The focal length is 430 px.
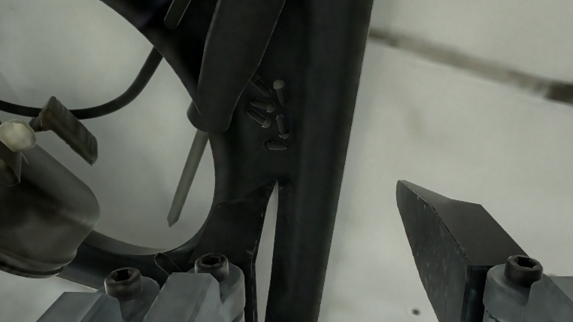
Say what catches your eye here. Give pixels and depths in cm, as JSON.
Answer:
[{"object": "black handled screwdriver", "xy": [251, 15], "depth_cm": 12.1}]

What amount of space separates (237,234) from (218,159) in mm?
73

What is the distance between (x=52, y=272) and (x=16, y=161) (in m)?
0.051

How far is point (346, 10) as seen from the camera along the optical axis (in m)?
0.121

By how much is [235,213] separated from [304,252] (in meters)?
0.088

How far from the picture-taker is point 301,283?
0.618 feet

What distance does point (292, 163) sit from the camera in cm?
16.4

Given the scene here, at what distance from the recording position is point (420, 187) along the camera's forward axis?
0.387 ft

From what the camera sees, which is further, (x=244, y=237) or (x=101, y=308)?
(x=244, y=237)

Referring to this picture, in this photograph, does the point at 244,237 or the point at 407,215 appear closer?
the point at 244,237

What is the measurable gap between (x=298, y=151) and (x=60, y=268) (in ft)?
0.397

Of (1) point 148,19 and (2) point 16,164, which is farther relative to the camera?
(2) point 16,164

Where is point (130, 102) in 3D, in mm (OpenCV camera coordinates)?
(-62, -23, 172)

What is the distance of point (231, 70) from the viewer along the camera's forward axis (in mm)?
132

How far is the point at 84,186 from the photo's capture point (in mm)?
210

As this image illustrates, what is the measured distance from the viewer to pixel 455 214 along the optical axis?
0.306ft

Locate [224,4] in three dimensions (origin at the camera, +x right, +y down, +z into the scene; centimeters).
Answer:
(-1.7, -4.4, 12.2)

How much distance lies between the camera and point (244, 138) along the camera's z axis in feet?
0.529
